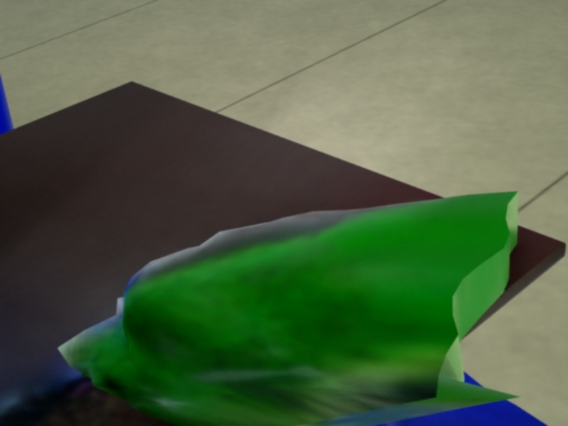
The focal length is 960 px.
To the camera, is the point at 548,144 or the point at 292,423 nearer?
the point at 292,423

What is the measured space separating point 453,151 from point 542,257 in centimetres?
150.8

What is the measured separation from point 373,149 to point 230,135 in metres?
1.392

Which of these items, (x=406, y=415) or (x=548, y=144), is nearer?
(x=406, y=415)

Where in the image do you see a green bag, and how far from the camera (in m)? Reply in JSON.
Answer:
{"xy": [225, 325], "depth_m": 0.368}

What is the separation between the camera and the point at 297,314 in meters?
0.369

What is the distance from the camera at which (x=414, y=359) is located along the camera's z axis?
36.6 centimetres

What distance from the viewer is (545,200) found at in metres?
1.756

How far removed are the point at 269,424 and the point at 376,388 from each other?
4.1cm

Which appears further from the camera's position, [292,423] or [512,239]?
[512,239]

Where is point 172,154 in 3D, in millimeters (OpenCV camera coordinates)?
(-70, -36, 605)

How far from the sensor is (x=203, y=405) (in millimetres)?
349

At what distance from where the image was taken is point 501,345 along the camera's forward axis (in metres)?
1.412

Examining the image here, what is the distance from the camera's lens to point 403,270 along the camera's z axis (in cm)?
39.7

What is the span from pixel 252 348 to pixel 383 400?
5.2 centimetres

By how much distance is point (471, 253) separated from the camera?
42.2 cm

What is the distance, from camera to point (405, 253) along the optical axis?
406 mm

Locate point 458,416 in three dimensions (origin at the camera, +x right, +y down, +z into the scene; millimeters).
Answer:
(117, 136, 647)
